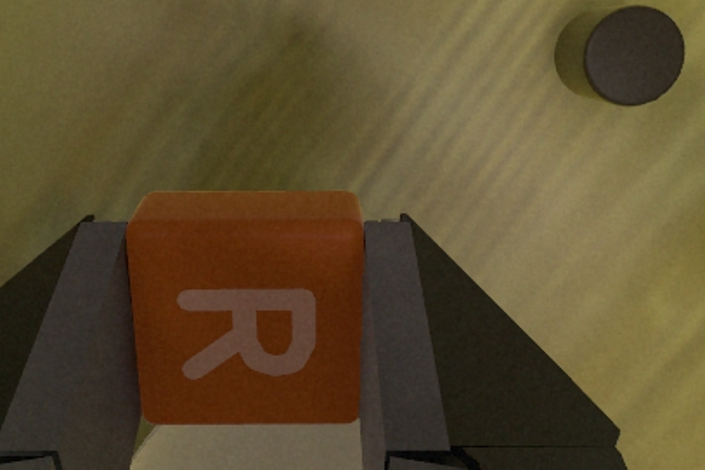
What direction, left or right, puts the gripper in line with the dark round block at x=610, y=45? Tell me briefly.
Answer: Right.
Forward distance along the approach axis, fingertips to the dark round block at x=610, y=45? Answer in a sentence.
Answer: That'd be 123 mm.
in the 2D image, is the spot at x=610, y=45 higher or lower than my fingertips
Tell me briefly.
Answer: In the 2D image, the spot at x=610, y=45 appears higher than the fingertips.
